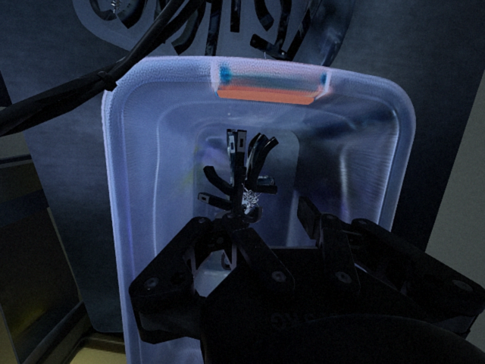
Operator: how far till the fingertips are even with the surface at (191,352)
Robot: 1.5 centimeters forward.
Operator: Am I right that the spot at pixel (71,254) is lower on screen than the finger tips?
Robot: Yes.
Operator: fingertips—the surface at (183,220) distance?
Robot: I estimate 22.0 centimeters.
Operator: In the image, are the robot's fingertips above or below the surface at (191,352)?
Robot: The robot's fingertips appear above the surface at (191,352) in the image.
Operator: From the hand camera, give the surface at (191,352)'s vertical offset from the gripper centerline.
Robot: Moving 24.9 centimeters down aligns it.
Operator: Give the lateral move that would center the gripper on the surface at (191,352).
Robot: That's 10.1 centimeters to the left.
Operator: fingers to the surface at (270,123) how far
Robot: The fingertips are 17.8 centimeters from the surface at (270,123).
